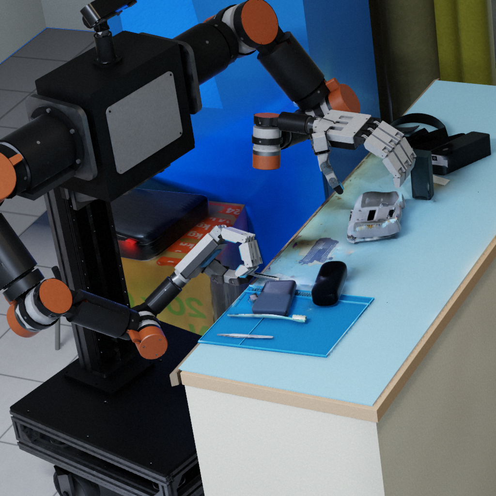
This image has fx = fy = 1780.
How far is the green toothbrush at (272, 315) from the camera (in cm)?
419.0
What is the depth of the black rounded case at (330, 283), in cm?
406.9
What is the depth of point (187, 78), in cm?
427.7
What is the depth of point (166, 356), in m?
4.80
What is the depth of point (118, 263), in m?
4.61
